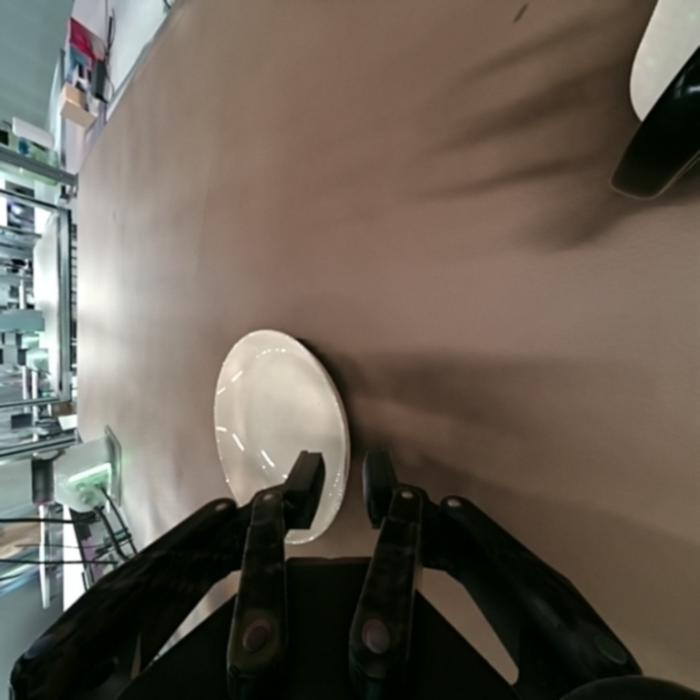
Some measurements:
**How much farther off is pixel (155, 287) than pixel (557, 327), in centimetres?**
Approximately 35.0 cm

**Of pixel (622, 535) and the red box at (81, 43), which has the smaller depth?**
Pixel (622, 535)

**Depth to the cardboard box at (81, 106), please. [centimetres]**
Approximately 77.7 cm

